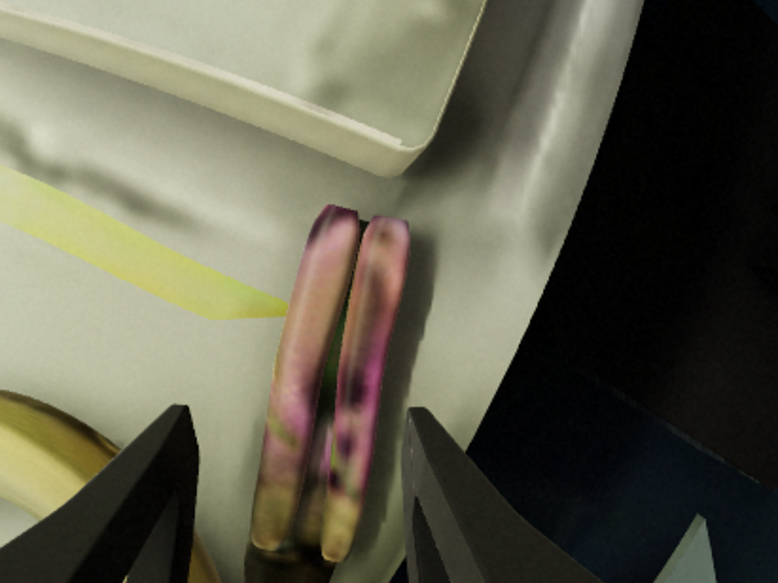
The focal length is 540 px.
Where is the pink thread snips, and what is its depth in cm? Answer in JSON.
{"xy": [330, 385], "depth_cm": 9.9}
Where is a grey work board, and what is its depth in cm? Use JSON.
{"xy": [322, 82], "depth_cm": 7.3}
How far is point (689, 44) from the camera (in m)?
0.544
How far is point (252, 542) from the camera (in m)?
0.103
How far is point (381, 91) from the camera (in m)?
0.073
